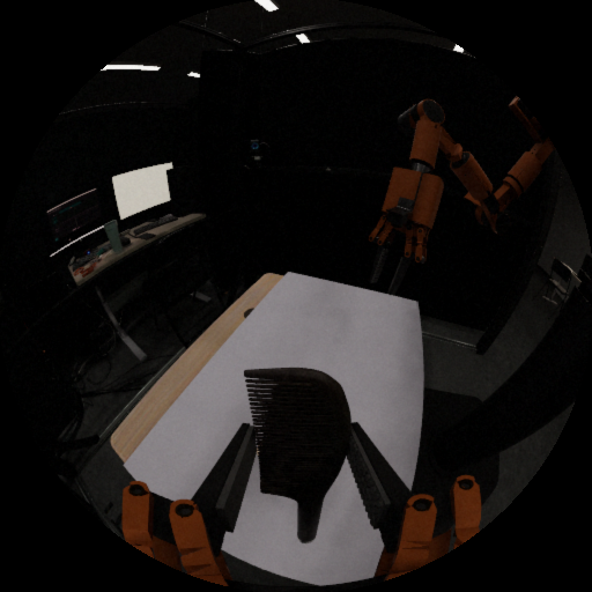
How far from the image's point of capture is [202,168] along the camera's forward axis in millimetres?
1128

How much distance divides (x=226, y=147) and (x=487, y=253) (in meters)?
1.960

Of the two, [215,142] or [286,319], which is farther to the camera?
[215,142]

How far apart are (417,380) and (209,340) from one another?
21.63 inches

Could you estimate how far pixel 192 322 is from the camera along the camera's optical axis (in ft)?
4.764

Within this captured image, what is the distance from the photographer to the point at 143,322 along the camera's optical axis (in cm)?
142.1

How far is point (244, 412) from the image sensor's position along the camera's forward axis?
0.354 meters

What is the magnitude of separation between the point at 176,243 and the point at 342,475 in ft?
3.744

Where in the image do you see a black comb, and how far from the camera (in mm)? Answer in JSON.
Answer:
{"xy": [302, 420], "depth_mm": 89}

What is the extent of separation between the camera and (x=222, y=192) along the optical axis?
132.5cm

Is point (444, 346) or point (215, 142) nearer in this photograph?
point (215, 142)

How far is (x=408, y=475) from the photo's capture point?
22.7cm

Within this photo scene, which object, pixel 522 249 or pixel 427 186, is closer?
pixel 427 186

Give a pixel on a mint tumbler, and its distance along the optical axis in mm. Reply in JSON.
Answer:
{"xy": [117, 244], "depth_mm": 821}

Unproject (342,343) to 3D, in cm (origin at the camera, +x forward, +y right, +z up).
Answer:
(50.2, 11.8, -12.1)

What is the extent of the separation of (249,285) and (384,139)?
5.047ft

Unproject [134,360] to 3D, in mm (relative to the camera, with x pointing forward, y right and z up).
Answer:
(1104, -1151, -458)

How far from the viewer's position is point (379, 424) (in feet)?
1.066

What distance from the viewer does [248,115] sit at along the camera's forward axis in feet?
3.491
